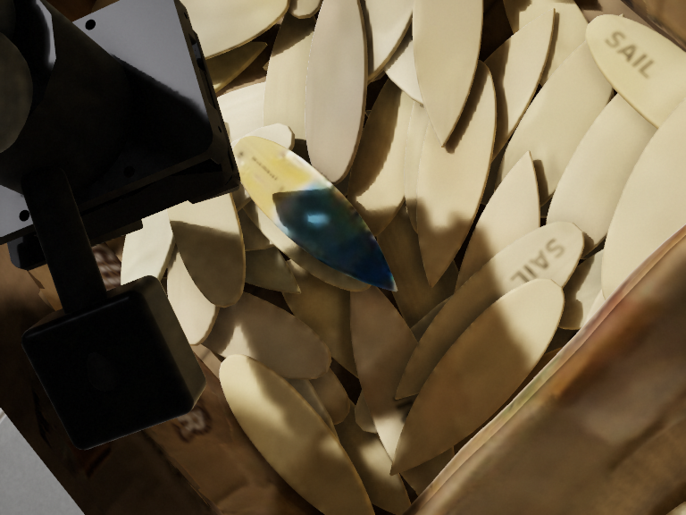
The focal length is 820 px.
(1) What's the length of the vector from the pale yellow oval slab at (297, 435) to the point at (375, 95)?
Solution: 17.0 cm
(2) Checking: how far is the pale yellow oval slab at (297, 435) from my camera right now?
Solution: It's about 37.1 cm away.
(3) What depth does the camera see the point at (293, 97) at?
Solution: Around 41.2 cm.
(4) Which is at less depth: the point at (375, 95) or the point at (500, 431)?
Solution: The point at (500, 431) is in front.
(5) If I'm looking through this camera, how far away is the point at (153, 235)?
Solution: Somewhere near 40.0 cm.
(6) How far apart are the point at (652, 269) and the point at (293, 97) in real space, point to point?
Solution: Roughly 21.7 cm.
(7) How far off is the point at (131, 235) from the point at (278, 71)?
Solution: Roughly 11.1 cm in a straight line.
